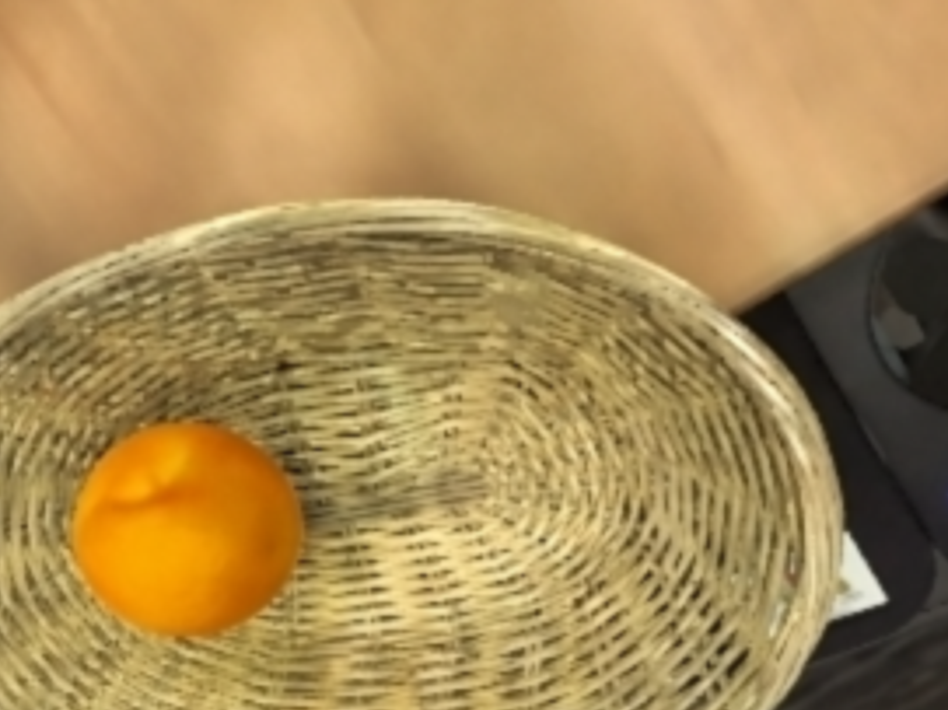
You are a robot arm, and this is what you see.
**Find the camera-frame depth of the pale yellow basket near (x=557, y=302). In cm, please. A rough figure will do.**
16 centimetres

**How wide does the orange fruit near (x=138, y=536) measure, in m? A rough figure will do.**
0.06 metres

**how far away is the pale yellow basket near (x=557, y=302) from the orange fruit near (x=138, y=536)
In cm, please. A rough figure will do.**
11 centimetres

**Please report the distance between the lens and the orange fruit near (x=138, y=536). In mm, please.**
182 millimetres

